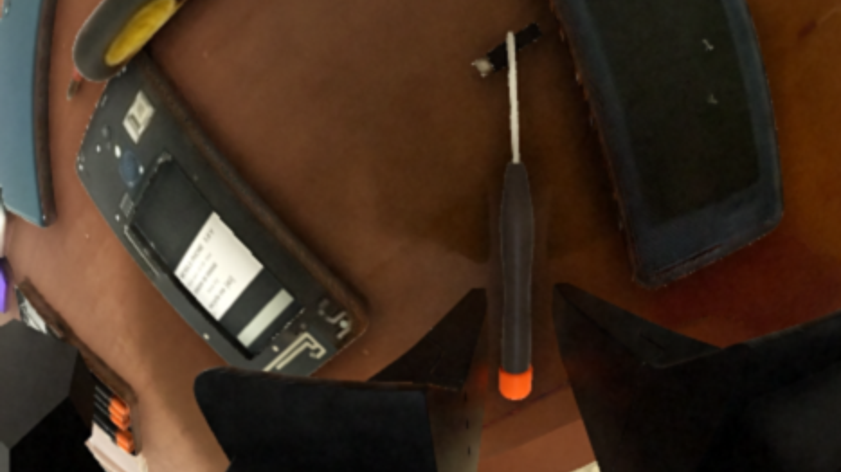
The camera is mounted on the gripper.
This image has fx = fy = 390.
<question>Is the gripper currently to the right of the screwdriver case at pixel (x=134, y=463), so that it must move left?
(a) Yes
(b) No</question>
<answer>a</answer>
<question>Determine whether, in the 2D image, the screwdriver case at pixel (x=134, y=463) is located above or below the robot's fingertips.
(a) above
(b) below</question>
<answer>b</answer>
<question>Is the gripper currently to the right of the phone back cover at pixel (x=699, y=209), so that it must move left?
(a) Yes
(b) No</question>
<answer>b</answer>
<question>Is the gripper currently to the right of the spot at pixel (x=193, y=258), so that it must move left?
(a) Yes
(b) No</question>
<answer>a</answer>
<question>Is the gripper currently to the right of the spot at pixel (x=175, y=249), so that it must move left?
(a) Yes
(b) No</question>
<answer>a</answer>
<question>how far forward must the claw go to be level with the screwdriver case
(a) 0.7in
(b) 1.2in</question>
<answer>a</answer>
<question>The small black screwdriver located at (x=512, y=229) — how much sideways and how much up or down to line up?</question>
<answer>left 0.1in; up 0.8in</answer>
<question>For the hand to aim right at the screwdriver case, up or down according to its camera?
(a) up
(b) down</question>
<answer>b</answer>
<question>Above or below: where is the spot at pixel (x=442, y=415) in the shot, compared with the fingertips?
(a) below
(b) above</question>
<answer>a</answer>
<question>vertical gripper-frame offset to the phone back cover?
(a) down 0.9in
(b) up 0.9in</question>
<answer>b</answer>
